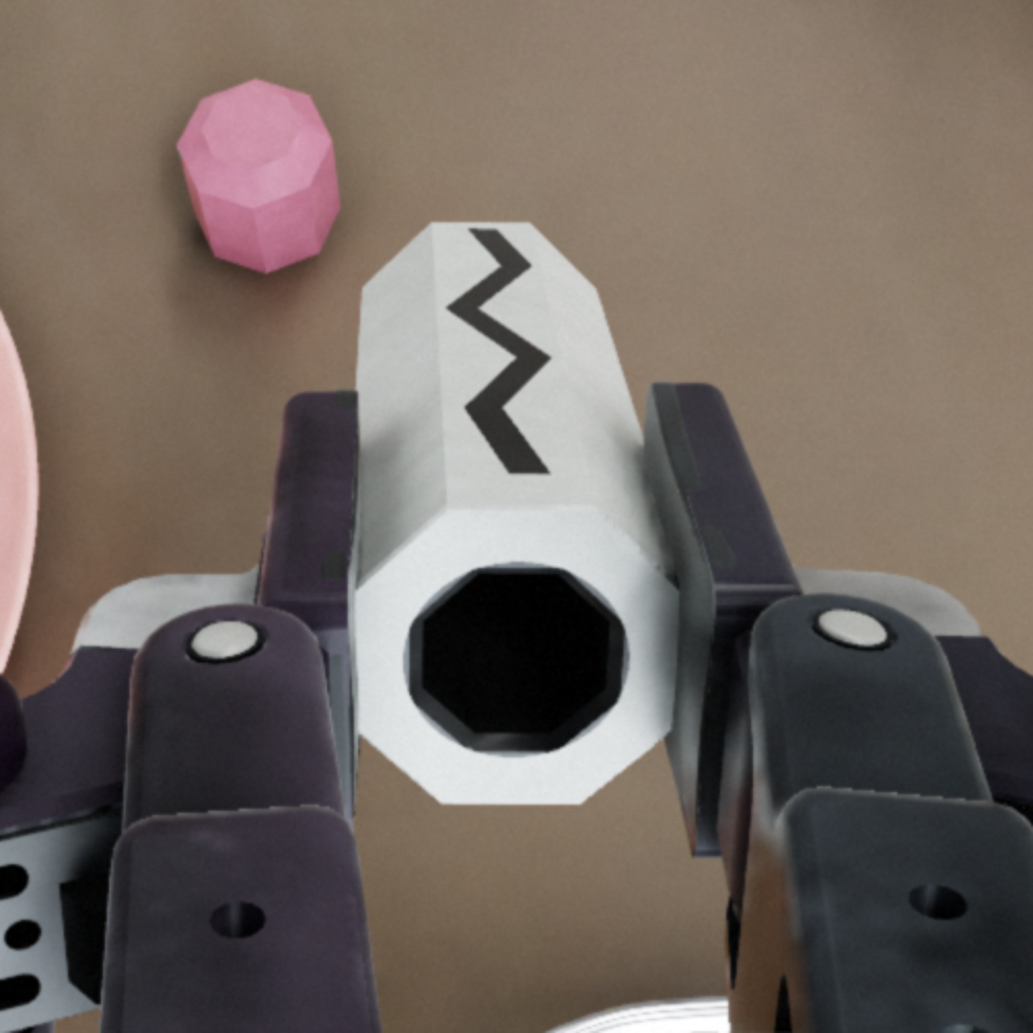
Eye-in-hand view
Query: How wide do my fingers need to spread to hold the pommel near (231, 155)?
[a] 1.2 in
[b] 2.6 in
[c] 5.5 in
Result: a
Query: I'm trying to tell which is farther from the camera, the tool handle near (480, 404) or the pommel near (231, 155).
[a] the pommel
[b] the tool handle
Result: a
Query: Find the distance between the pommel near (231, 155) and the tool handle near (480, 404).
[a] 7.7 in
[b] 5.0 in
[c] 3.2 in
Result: a
